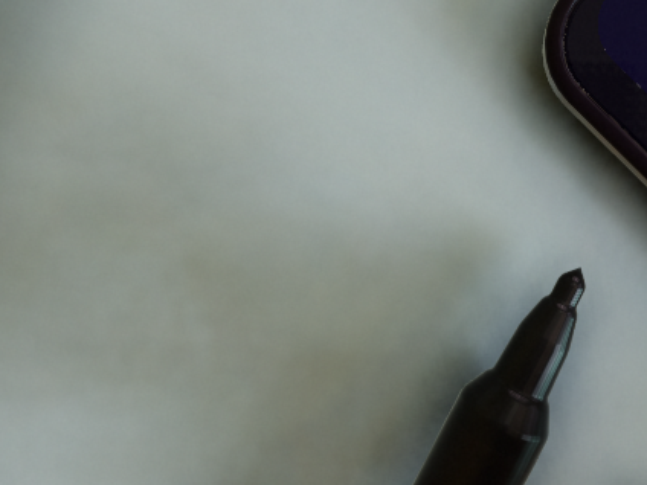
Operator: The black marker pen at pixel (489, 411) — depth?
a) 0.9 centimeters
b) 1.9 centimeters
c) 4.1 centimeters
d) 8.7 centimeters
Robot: d
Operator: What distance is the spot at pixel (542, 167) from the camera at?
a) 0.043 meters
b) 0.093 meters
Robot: b
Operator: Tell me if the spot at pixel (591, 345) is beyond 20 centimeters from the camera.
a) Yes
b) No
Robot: b
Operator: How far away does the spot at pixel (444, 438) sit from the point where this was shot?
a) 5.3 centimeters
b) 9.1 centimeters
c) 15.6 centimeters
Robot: b
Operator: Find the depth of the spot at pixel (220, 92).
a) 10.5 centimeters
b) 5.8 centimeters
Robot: a
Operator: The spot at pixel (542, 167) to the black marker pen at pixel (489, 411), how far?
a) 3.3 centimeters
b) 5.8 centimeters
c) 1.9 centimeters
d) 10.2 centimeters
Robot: a
